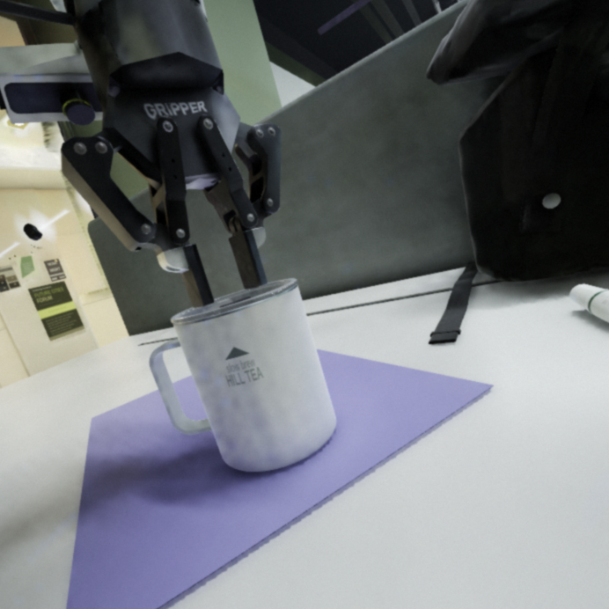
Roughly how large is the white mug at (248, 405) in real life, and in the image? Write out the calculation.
Physical size ≈ 9.8 cm
Opposite edges: (219, 313), (269, 469)
Size in pixels = sqrt((269 - 219)^2 + (469 - 313)^2) = 164 px
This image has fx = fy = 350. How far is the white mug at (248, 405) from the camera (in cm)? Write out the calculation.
Depth = focal length * physical size / size in pixels = 350 * 9.8 / 164 = 20.9 cm
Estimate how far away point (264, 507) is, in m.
0.182
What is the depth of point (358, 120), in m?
0.660
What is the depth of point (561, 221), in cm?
38.0
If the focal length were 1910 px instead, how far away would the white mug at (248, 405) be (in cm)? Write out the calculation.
Depth = focal length * physical size / size in pixels = 1910 * 9.8 / 164 = 114.1 cm
